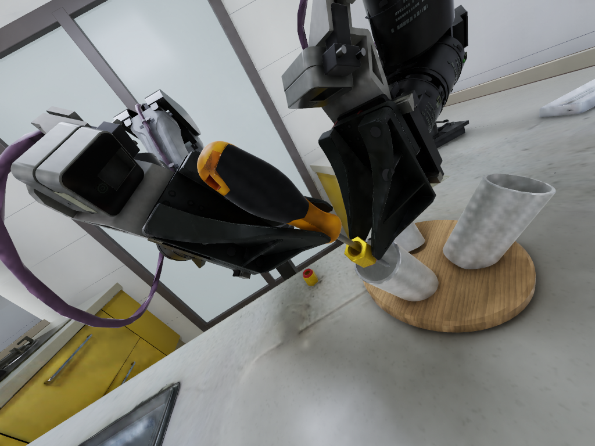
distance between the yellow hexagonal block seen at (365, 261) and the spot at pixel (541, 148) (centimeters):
47.9
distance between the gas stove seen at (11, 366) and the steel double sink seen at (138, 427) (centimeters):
135.3
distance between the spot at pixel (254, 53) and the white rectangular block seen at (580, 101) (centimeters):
141.4
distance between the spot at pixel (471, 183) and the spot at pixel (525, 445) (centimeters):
38.9
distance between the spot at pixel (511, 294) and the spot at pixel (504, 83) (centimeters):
96.1
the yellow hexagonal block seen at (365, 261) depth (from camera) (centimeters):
17.5
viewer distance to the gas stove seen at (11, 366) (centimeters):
92.1
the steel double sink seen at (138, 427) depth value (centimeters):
30.1
